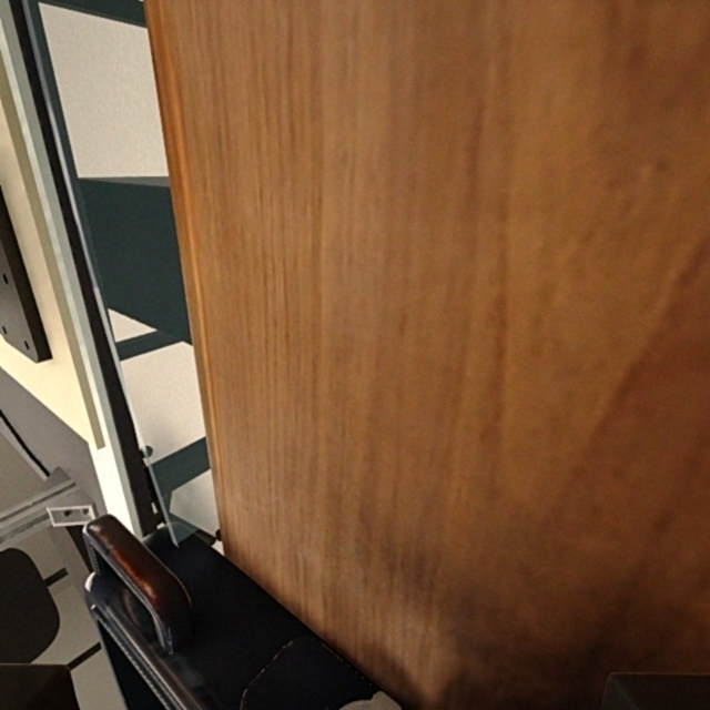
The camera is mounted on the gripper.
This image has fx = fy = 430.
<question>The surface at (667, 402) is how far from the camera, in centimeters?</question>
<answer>6.8 cm</answer>
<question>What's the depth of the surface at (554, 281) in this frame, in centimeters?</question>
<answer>7.3 cm</answer>
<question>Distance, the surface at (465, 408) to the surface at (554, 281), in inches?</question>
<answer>1.3 in</answer>
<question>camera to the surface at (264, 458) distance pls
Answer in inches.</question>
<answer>5.9 in</answer>
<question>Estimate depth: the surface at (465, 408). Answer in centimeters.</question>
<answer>9.2 cm</answer>
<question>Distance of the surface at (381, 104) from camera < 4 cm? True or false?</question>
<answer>false</answer>
